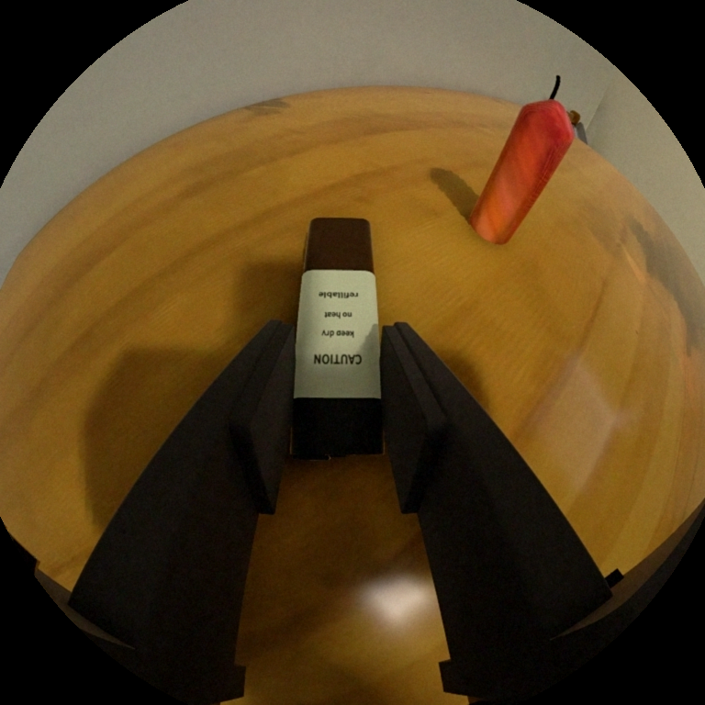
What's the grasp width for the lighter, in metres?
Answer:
0.023 meters
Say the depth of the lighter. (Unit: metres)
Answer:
0.065 meters
